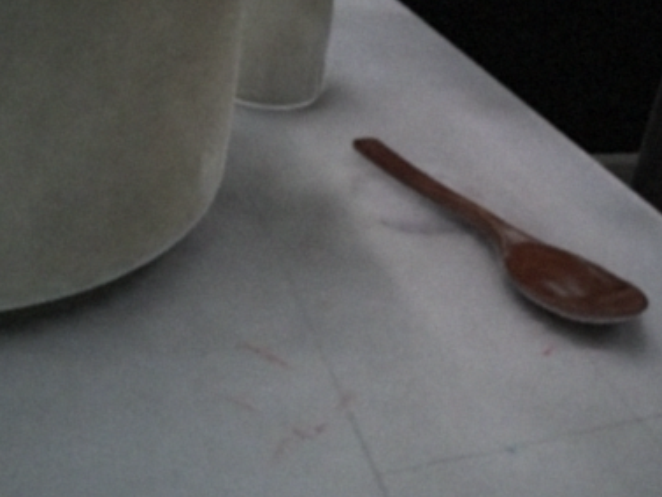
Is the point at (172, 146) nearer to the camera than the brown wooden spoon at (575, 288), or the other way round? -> point at (172, 146)
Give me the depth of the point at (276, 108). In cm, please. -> 44.0
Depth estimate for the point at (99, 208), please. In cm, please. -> 24.4
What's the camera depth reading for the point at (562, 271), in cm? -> 31.3
